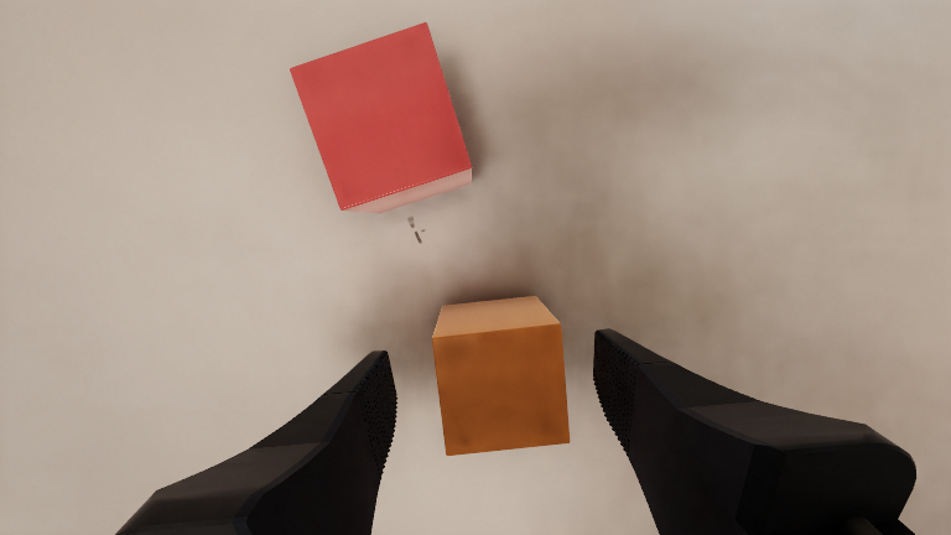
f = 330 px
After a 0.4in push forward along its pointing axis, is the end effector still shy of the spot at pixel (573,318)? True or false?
True
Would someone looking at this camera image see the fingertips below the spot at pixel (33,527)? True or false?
False.
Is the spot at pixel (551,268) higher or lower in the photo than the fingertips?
In the photo, the spot at pixel (551,268) appears higher than the fingertips.
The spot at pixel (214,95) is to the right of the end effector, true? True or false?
False
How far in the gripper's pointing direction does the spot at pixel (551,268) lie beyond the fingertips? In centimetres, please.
3cm forward.
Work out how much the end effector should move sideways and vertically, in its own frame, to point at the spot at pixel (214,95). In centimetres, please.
Move 11cm left and 9cm up.
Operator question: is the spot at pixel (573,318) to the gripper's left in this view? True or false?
False
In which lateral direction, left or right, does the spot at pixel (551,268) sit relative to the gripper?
Right!
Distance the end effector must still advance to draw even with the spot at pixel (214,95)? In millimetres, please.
43mm along the approach axis.
